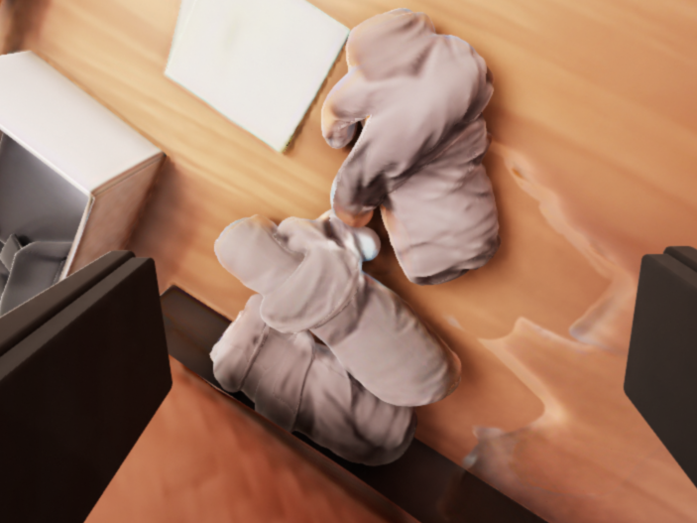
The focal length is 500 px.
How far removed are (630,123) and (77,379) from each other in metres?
0.201

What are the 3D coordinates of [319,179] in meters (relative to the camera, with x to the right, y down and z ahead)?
(-0.014, -0.042, 0.242)

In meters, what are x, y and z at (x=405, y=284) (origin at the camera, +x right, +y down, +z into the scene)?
(0.029, 0.010, 0.260)

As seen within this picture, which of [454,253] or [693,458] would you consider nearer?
[693,458]

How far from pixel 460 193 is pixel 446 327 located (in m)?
0.091

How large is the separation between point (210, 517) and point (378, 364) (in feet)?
0.316

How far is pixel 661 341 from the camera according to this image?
2.58 inches

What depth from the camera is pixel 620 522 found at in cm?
30.2

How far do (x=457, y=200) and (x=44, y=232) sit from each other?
0.784 ft

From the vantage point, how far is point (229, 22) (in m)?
0.210

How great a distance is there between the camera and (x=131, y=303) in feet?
0.222

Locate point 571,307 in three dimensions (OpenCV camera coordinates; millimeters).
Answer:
(105, 19, 237)

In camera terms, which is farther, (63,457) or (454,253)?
(454,253)

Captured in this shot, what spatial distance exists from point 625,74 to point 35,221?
1.007 feet

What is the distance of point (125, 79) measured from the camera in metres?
0.246

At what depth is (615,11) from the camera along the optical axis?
0.169 metres

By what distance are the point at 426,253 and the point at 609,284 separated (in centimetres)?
8.5

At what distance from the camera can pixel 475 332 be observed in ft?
0.860

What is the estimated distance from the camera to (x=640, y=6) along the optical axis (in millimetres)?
166

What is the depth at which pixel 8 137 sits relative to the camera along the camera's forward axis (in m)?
0.264
